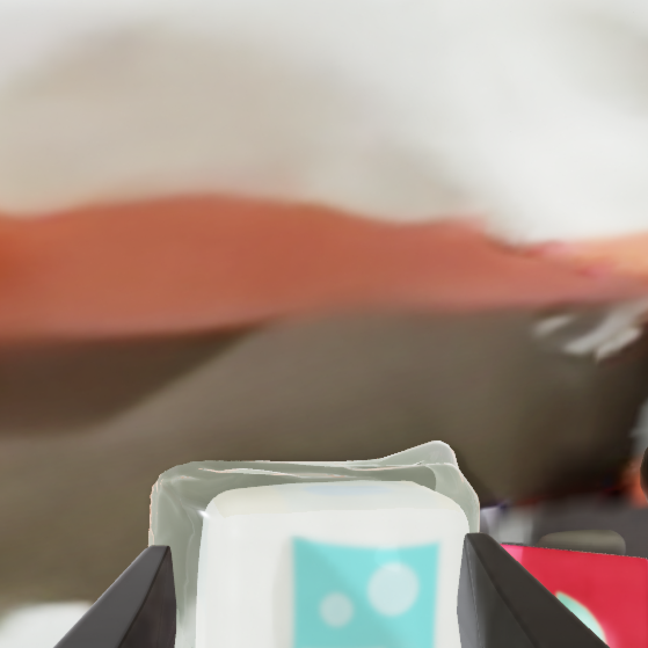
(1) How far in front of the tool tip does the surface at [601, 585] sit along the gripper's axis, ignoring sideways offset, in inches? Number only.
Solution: 2.0
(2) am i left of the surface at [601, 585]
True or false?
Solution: true
